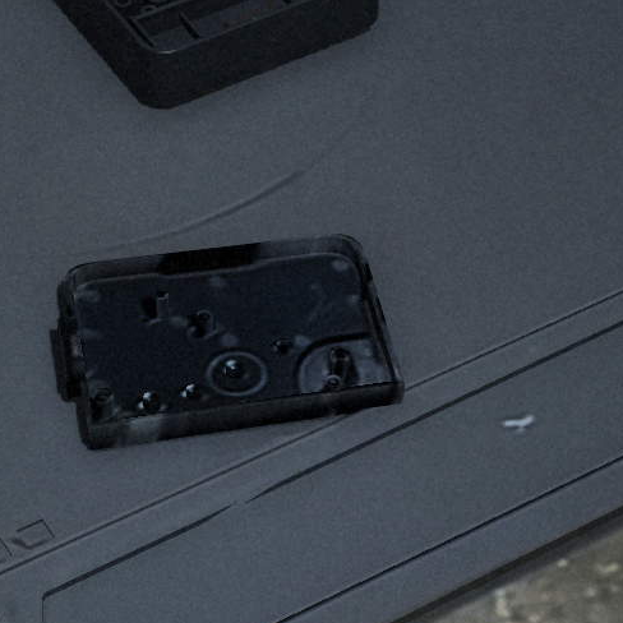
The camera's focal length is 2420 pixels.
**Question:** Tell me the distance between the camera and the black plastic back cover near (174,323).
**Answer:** around 44.9 centimeters

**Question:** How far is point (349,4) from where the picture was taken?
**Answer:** around 49.8 centimeters

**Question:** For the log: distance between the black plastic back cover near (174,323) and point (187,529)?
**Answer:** around 4.7 centimeters

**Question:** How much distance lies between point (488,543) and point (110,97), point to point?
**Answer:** around 13.7 centimeters

